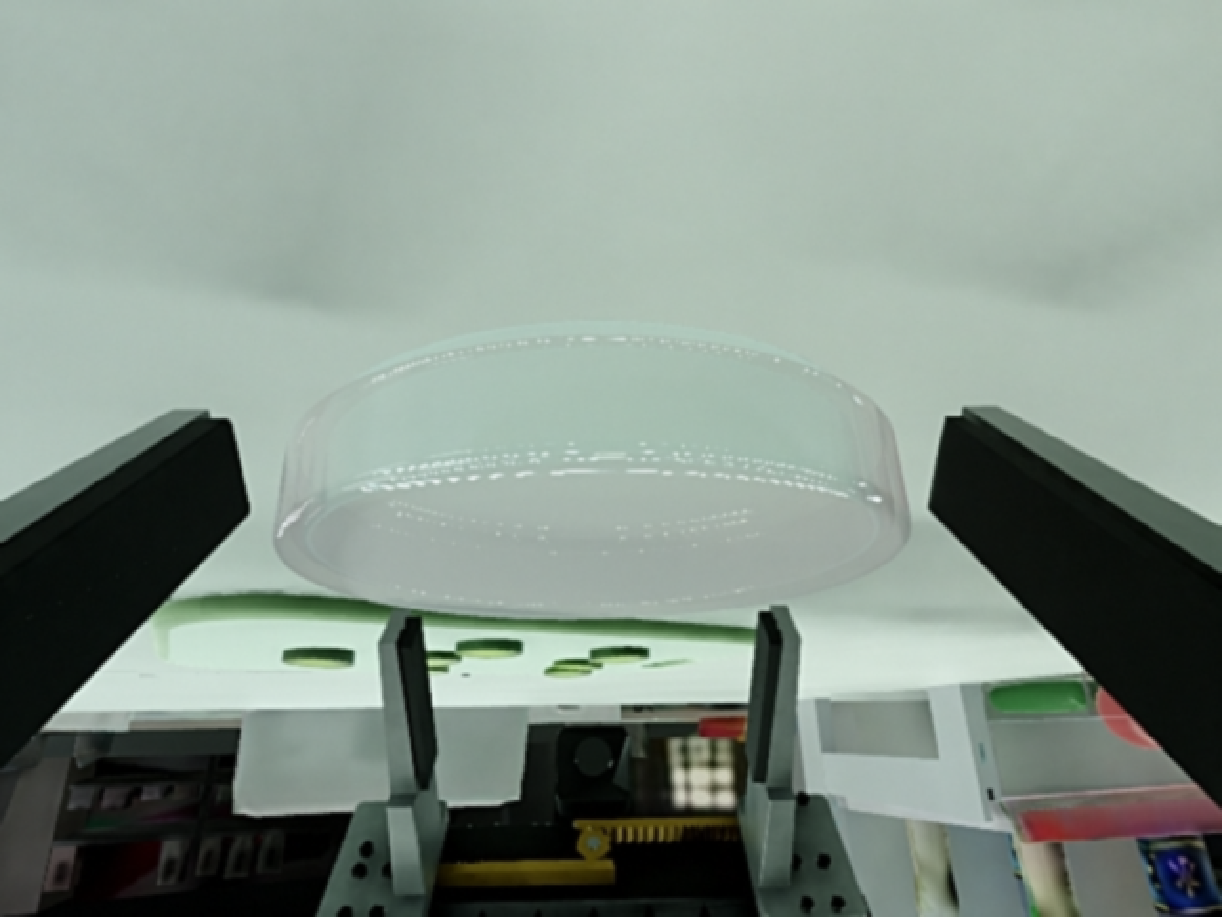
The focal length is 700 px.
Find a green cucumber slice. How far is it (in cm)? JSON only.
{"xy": [338, 654], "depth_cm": 32.3}
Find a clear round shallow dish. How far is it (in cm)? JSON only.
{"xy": [661, 522], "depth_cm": 9.7}
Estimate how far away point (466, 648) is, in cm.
30.9
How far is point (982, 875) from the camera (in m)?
1.111
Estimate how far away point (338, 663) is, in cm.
33.2
